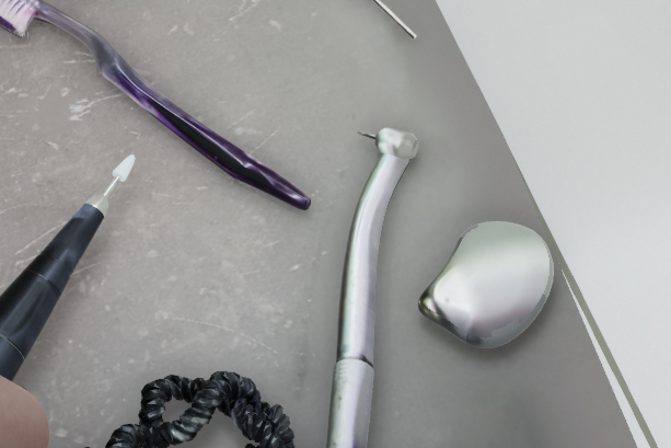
For the shiny silver rounded blob, the width is 1.7 in.
The camera sees the silver rotary handpiece at column 367, row 224 at a depth of 41.7 in.
The distance separating the shiny silver rounded blob at column 506, row 282 and the black rotary handpiece at column 27, row 308 is roughly 7.8 in.
